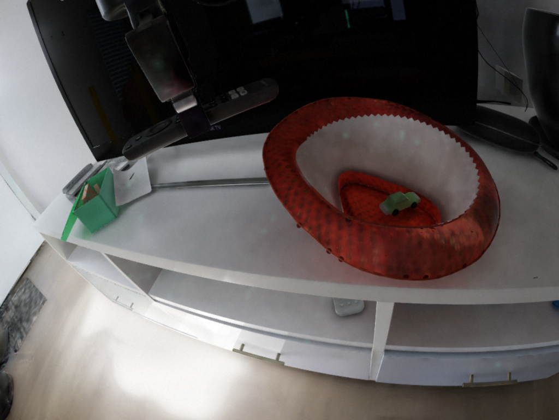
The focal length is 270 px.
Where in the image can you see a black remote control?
[259, 88]

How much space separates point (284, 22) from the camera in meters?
0.321

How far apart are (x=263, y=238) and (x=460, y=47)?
14.92 inches

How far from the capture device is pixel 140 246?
0.395 metres

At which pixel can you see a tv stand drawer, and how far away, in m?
(400,364), 0.395 m

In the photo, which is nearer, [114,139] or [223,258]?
[223,258]

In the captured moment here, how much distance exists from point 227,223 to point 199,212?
0.226 ft

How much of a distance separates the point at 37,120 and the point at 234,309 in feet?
4.900

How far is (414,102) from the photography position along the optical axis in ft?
1.121

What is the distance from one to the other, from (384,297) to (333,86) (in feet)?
0.986

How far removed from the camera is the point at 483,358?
12.00 inches

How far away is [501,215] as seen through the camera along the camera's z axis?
0.247 metres

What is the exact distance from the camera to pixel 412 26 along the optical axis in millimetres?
269

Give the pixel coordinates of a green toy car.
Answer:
(392,208)

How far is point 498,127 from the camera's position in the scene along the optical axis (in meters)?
0.306

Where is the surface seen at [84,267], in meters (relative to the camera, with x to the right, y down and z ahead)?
(-0.662, 0.196, 0.730)

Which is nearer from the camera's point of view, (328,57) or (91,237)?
(328,57)

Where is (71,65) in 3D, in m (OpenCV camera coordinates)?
(-0.529, -0.367, 0.465)

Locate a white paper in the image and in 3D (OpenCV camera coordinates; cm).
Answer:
[125, 196], at (-33.6, -3.0, 51.7)

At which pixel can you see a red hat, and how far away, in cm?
[378,140], 30.9 cm

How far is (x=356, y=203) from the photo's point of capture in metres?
0.318

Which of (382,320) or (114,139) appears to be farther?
(114,139)
